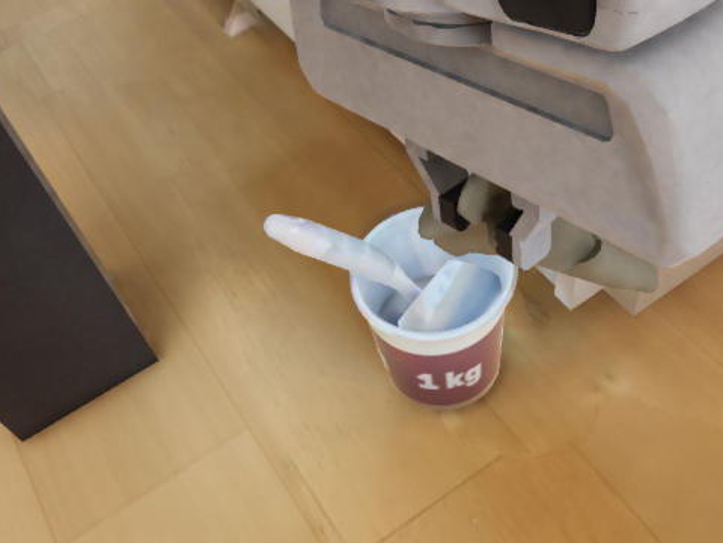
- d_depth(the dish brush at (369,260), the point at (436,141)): 29.1cm
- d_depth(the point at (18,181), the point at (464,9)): 32.9cm
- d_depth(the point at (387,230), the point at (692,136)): 43.4cm
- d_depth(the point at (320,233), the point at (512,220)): 23.6cm
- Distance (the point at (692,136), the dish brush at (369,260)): 39.3cm
